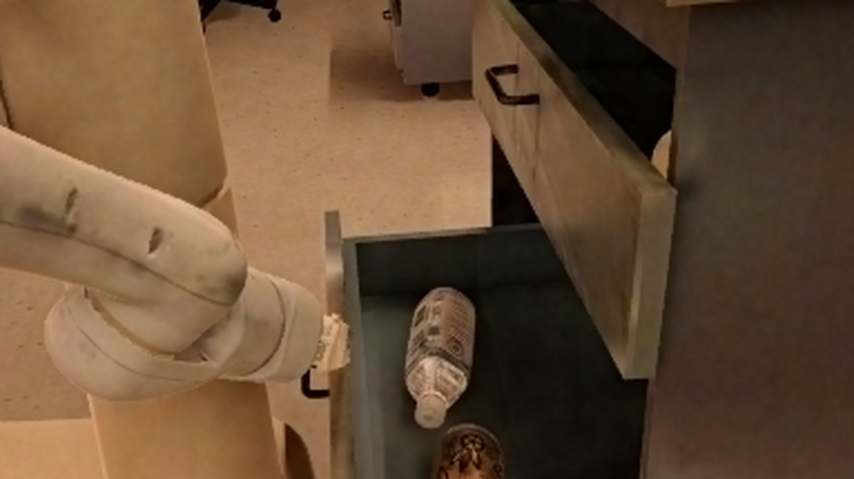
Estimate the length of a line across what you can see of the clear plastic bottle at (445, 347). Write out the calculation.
True span ≈ 7.2 cm
Opposite edges: (408, 341), (472, 352)
Span in the image = √((472 - 408)² + (352 - 341)²) = 65 px
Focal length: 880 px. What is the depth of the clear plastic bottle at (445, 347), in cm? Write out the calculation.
Depth = focal length × true span / span in the image = 880 × 7.2 / 65 = 97.5 cm
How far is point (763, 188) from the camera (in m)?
0.488
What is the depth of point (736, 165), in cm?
48.2
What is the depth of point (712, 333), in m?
0.527
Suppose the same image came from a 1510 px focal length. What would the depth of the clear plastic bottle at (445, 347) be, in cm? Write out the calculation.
Depth = focal length × true span / span in the image = 1510 × 7.2 / 65 = 167.3 cm
